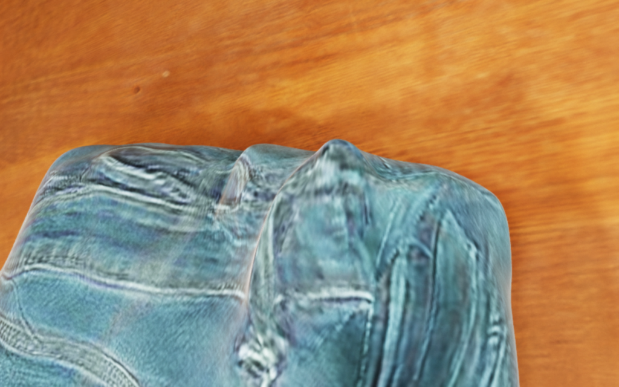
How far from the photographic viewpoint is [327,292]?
0.19 metres

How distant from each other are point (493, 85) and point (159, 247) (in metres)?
0.15

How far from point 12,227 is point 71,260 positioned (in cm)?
17.3

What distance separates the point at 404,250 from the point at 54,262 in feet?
0.54

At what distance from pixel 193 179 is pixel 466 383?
147mm

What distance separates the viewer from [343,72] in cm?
30.3

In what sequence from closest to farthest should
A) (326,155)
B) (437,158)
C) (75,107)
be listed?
(326,155) < (437,158) < (75,107)

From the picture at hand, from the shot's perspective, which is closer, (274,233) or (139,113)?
(274,233)

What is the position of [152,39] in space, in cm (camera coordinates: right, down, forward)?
(-9.7, -9.5, 40.4)

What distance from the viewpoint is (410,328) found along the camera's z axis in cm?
17.7

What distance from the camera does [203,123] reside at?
0.35 m

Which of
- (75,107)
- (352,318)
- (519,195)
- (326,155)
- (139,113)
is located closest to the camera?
(352,318)

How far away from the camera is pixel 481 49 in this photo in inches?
10.40

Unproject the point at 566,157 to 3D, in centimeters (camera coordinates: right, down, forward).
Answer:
(9.0, -1.3, 22.9)

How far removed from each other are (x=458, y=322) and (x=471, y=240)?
31 millimetres

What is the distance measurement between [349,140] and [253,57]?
0.287ft

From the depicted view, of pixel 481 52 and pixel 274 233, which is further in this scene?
pixel 481 52

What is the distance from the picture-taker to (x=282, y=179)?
0.23 m

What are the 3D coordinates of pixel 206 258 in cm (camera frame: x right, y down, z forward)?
(-4.0, 2.5, 25.3)

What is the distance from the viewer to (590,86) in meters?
0.23

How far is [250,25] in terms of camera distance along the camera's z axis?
0.35m

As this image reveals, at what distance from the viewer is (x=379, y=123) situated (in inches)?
11.09

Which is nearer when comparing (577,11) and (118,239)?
(577,11)
